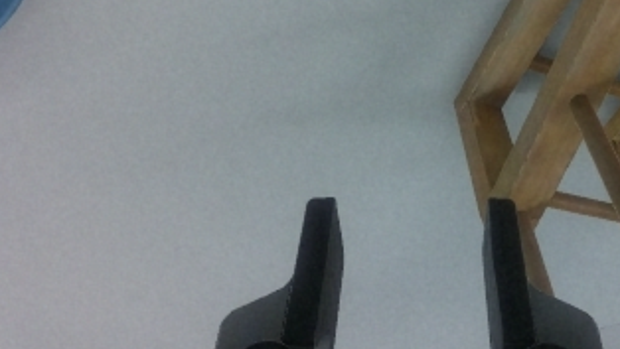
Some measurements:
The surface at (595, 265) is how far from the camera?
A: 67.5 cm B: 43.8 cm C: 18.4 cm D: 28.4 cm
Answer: B
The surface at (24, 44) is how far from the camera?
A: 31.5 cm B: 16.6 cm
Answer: A
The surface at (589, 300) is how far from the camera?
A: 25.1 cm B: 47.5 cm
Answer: B
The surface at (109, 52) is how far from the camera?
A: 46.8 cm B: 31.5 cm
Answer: B
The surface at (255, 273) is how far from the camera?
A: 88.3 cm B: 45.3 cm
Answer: B
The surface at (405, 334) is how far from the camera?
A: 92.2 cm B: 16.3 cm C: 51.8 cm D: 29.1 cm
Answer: C
